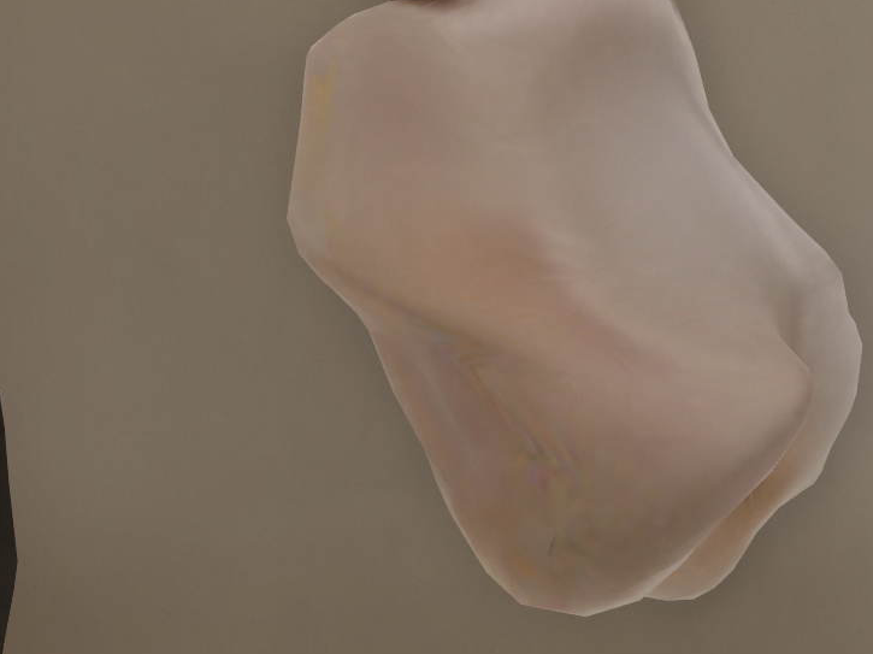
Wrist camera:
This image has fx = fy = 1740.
### left or right of the gripper, pixel <346, 142>?
Left

### How much space is there between your fingertips and pixel <508, 40>?
26 mm

### How far forward of the tool tip is pixel <346, 142>, along the tool axis?
17 mm

### If we only count the gripper's forward direction, how far is pixel <683, 570> from the fingertips?
10 mm

### Pixel <683, 570>, left or right of the fingertips, and how much?
Right by 9 mm

